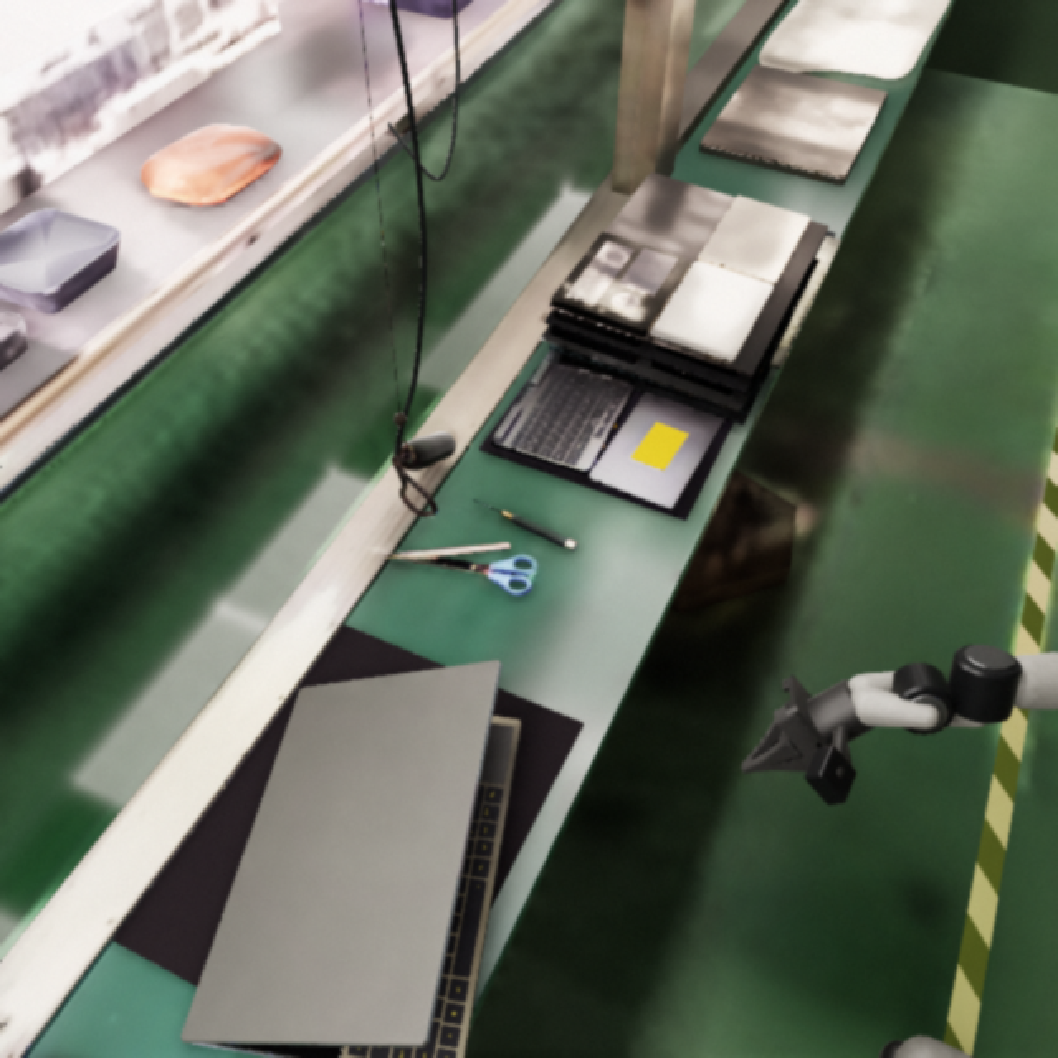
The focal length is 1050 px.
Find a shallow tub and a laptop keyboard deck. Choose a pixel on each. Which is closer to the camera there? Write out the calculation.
Shallow tub: pixel (37, 271), depth ≈ 80.7 cm
Laptop keyboard deck: pixel (546, 425), depth ≈ 143.5 cm
Depths: 80.7 < 143.5
Closer: shallow tub
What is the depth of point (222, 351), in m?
1.581
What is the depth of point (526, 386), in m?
1.490
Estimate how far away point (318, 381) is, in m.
1.539
